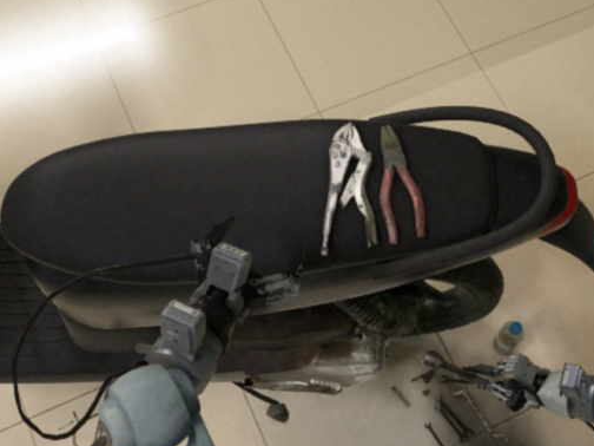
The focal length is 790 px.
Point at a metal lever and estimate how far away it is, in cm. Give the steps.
Location: (276, 385)
Opposite edges: (244, 380), (341, 388)
Apparent size = √((341 - 244)² + (388 - 380)²) = 97 px
Real size ≈ 20.9 cm
Depth = focal length × real size / apparent size = 790 × 20.9 / 97 = 170.2 cm
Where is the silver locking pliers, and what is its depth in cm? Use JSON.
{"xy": [356, 185], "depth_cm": 123.3}
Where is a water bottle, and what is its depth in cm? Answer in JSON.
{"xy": [501, 348], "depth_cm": 196.5}
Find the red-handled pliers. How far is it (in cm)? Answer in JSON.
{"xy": [390, 144], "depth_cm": 125.5}
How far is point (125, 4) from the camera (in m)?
2.398
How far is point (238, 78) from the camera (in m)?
2.311
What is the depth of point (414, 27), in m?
2.403
